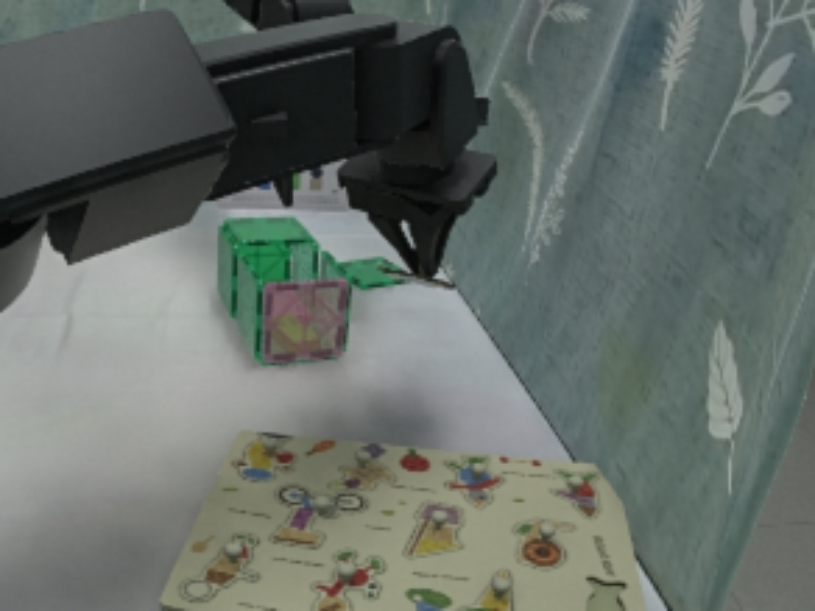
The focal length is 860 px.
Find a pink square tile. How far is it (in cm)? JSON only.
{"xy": [316, 305], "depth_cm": 75.0}
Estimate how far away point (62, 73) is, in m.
0.367
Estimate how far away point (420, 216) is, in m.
0.593
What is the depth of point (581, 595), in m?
0.496
